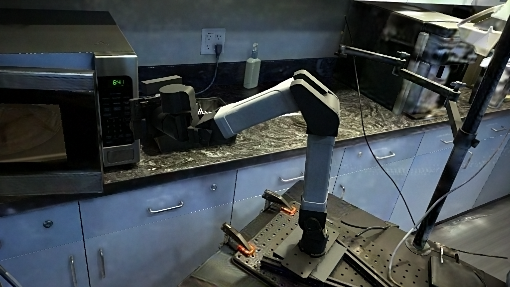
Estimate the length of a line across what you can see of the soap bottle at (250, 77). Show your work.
Actual span ~ 14.0 cm
Opposite edges: (249, 88), (253, 58)
Apparent span = sqrt((253 - 249)**2 + (88 - 58)**2) = 30 px
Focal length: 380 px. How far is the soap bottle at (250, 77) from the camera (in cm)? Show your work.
Distance from the camera = focal length * actual span / apparent span = 380 * 14.0 / 30 = 177.3 cm
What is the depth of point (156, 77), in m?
1.58
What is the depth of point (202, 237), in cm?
135.9
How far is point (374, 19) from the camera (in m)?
1.75
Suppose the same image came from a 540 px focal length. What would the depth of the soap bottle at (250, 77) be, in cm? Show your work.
Distance from the camera = focal length * actual span / apparent span = 540 * 14.0 / 30 = 252.0 cm
